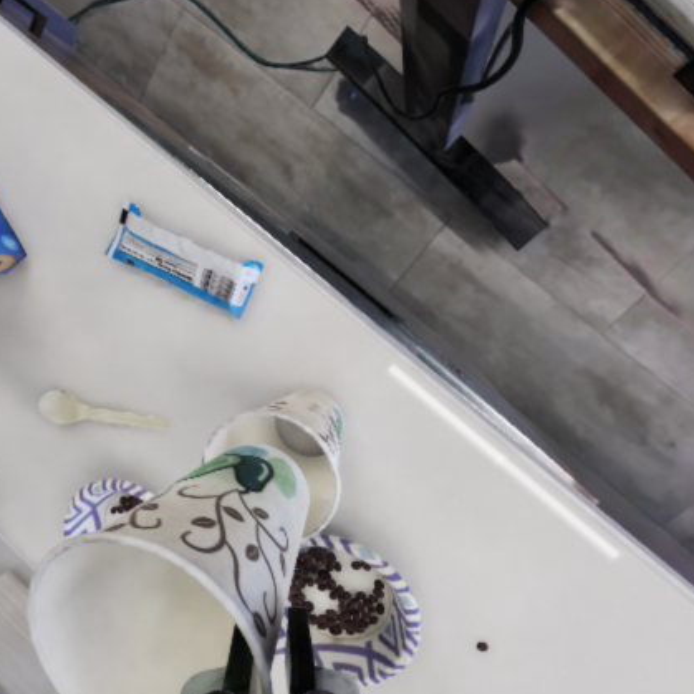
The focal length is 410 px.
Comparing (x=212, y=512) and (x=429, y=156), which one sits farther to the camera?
(x=429, y=156)

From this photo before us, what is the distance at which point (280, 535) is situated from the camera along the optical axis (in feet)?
0.510

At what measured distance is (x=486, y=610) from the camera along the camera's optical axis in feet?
1.153

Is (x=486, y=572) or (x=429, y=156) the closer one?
(x=486, y=572)

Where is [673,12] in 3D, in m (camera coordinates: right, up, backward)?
(0.195, 0.204, -0.325)

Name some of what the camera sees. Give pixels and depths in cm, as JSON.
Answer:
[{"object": "patterned paper bowl", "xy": [396, 646], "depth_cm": 33.5}, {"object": "wrapped snack bar", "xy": [134, 232], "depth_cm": 33.1}]

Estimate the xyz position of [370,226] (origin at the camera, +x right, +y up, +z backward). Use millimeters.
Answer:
(36, 305, -1172)

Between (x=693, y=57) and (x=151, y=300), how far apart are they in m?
0.429

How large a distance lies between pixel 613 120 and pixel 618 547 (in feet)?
3.439

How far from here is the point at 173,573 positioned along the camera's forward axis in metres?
0.178

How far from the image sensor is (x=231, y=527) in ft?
0.435

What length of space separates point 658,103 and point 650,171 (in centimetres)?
86.2

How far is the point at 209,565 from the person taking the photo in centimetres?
11.1

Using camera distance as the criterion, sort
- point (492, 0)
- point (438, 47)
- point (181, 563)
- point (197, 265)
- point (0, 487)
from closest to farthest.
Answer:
point (181, 563), point (197, 265), point (0, 487), point (492, 0), point (438, 47)

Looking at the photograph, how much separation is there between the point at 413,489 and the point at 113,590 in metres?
0.247

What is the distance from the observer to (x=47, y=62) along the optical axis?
0.342 metres

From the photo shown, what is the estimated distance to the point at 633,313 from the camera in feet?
3.693

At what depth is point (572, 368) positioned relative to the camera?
3.789 feet
